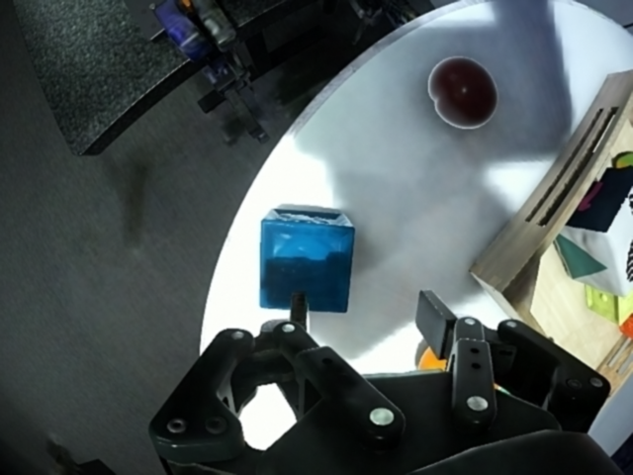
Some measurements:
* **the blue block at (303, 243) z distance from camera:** 186mm.
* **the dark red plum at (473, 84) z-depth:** 169mm.
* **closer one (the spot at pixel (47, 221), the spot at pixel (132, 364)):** The spot at pixel (47, 221).
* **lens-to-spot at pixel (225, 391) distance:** 86mm.
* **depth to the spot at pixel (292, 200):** 231mm.
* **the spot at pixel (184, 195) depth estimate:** 1265mm.
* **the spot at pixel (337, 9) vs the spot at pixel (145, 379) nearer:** The spot at pixel (337, 9).
